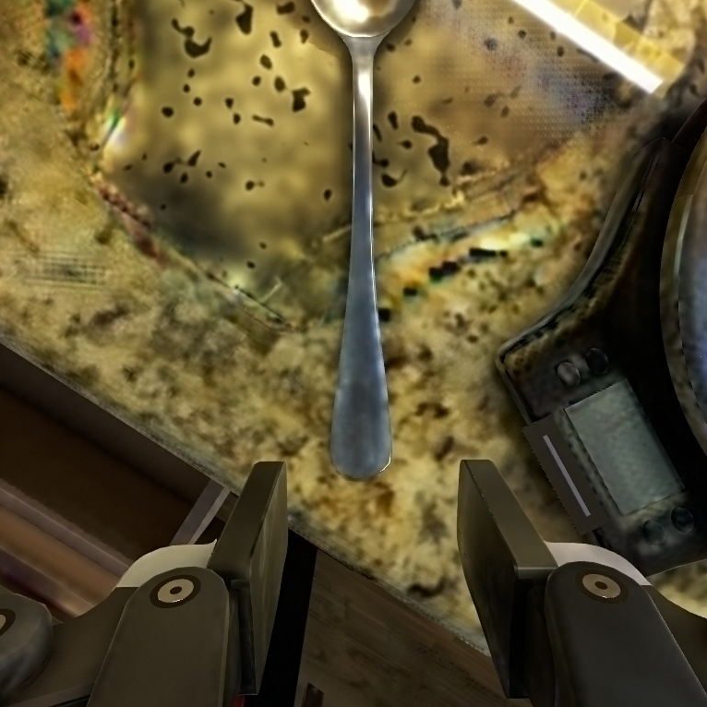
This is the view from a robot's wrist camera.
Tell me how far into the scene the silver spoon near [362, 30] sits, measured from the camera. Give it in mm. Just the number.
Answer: 142
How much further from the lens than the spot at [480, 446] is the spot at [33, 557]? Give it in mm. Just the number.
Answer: 69
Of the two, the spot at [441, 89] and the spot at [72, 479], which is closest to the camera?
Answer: spot at [441, 89]
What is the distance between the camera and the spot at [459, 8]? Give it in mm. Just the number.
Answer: 146
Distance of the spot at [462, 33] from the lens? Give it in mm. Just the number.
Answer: 146
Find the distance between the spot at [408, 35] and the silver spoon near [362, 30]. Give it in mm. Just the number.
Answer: 16
